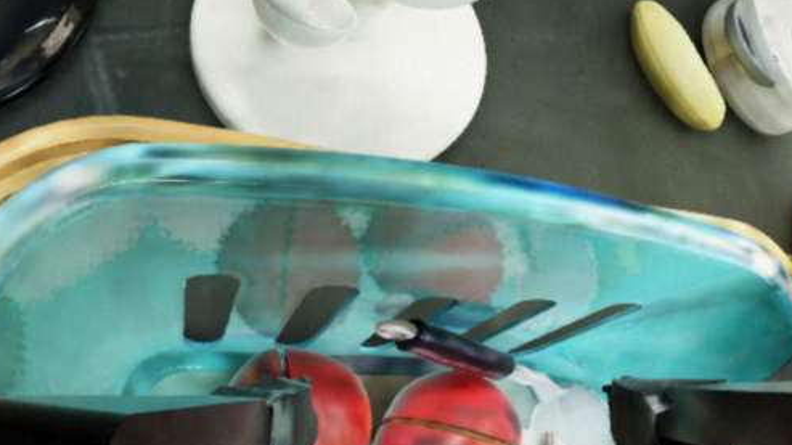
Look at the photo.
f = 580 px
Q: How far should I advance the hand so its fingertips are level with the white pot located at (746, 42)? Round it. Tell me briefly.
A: About 21 centimeters, forward only.
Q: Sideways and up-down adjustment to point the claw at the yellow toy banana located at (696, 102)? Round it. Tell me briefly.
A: Adjust 15 centimeters to the right and 9 centimeters up.
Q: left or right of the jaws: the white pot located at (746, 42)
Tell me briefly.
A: For the white pot located at (746, 42), it's right.
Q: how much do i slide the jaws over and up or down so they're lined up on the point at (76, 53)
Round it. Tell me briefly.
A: Move 15 centimeters to the left and 10 centimeters up.
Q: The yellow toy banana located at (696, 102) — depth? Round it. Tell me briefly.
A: Roughly 31 centimeters.
